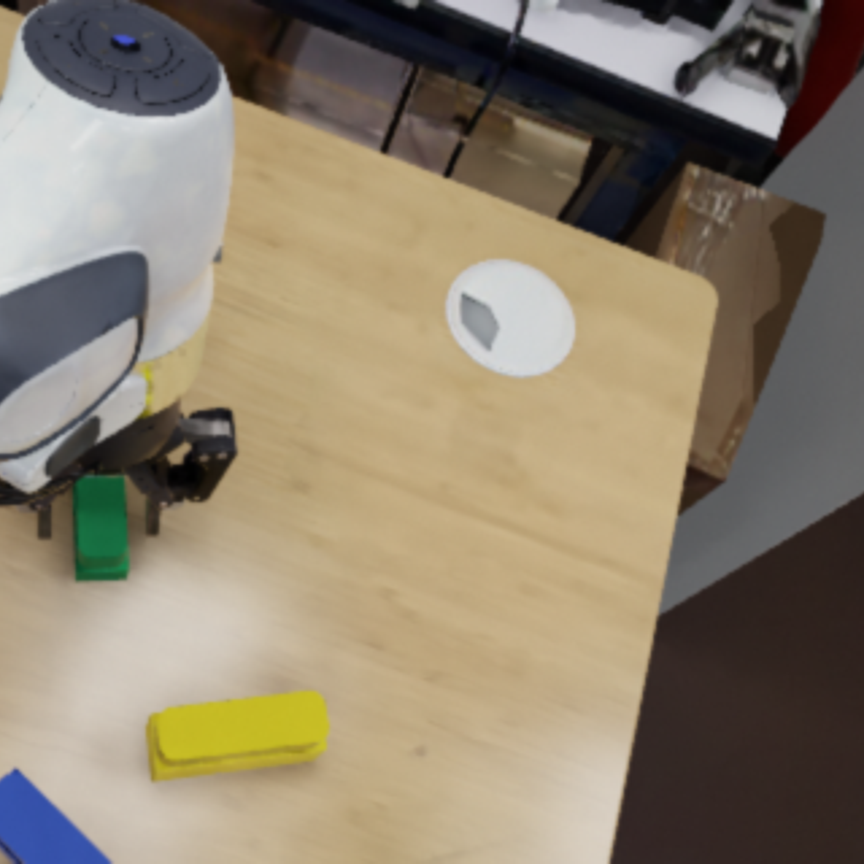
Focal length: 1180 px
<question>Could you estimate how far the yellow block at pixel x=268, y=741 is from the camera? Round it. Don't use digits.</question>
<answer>Sixty-three centimetres.</answer>
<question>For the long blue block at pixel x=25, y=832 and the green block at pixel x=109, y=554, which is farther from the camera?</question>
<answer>The green block.</answer>
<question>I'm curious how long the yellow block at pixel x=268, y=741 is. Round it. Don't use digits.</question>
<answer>Ten centimetres.</answer>
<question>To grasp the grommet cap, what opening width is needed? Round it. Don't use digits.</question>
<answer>Nine centimetres.</answer>
